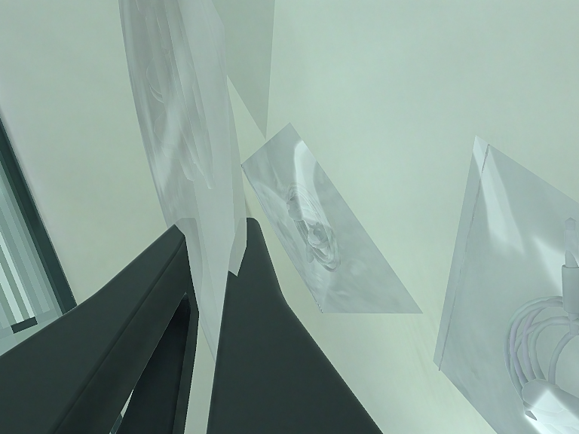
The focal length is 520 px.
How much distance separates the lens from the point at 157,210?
0.351 m

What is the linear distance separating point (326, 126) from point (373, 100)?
42 mm

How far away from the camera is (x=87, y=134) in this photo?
1.095 feet

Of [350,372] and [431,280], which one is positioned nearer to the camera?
[431,280]

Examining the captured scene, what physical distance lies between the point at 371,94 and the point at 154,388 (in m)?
0.152

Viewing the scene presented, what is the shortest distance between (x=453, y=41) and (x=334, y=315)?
0.621 ft

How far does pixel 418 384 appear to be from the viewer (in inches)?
9.96

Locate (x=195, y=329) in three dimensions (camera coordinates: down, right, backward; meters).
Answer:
(0.022, -0.018, -0.099)

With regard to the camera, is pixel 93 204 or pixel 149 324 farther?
pixel 93 204

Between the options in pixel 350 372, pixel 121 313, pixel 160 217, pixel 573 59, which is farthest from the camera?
pixel 160 217

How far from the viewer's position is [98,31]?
1.109ft

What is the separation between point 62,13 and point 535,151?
301 millimetres

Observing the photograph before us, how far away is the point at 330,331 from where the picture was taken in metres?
0.324

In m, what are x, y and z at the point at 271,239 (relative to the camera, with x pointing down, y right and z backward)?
(0.015, -0.013, -0.359)

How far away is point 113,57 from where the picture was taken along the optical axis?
34.2cm

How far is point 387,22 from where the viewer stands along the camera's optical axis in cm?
18.4

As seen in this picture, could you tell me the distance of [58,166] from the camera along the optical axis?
1.070ft

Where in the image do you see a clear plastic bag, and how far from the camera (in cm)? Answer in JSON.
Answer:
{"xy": [186, 44], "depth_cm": 6.4}
